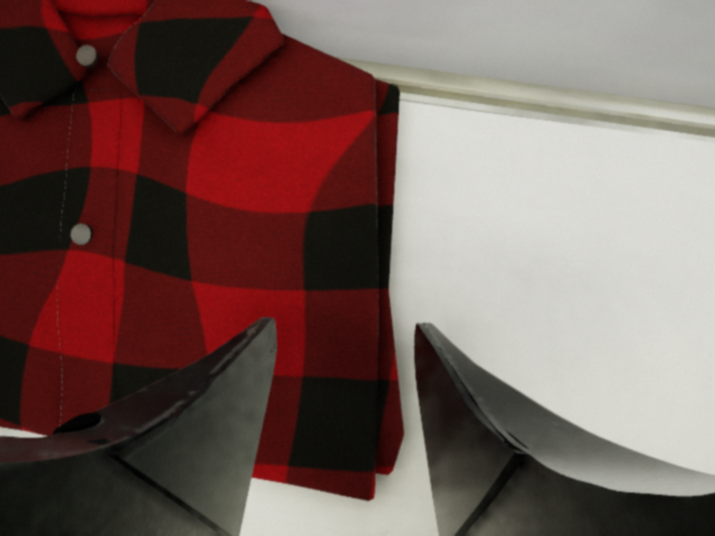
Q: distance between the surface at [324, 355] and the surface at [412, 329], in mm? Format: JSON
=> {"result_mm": 45}
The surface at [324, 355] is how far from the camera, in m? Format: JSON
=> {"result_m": 0.196}
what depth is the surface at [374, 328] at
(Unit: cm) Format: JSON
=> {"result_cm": 19.7}
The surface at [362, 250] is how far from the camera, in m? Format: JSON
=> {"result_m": 0.196}
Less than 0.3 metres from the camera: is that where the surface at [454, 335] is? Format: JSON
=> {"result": true}
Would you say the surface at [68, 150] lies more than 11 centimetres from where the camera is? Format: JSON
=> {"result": true}
